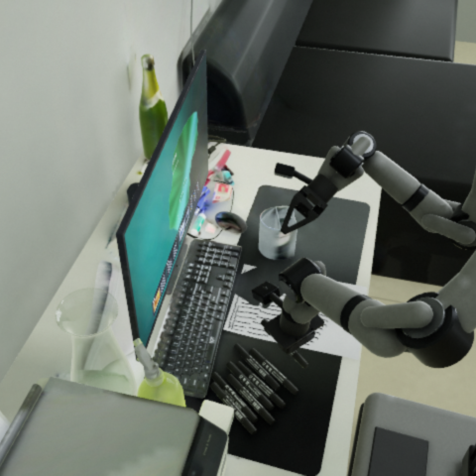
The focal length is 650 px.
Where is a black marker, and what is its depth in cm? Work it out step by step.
Location: (268, 364)
Edges: (262, 361), (297, 393)
Size in pixels = √((297 - 262)² + (393 - 361)²) = 47 px
Actual size ≈ 10.0 cm
Depth = focal length × actual size / size in pixels = 650 × 10.0 / 47 = 138.3 cm
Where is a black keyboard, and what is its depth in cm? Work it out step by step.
Location: (201, 266)
Edges: (166, 309), (223, 323)
Size in pixels = √((223 - 166)² + (323 - 309)²) = 59 px
Actual size ≈ 13.4 cm
Depth = focal length × actual size / size in pixels = 650 × 13.4 / 59 = 147.6 cm
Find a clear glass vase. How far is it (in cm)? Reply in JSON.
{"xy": [90, 360], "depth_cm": 117.4}
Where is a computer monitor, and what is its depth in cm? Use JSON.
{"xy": [149, 214], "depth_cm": 119.5}
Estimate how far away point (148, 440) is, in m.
1.110
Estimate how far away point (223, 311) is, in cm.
148.0
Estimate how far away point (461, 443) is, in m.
1.835
